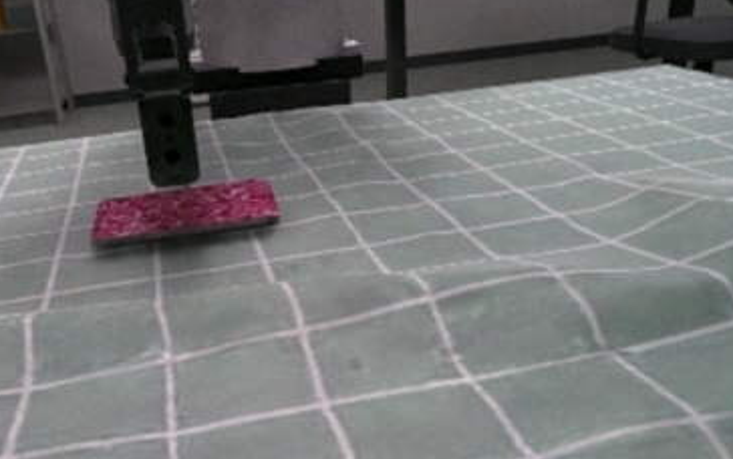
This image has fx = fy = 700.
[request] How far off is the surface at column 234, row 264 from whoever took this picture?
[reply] 309 mm.
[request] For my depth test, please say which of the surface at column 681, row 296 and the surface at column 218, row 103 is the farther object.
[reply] The surface at column 218, row 103.
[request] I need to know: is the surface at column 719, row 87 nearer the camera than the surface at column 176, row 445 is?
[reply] Nope.
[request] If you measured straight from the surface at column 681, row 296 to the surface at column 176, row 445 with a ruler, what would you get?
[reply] 174 mm.
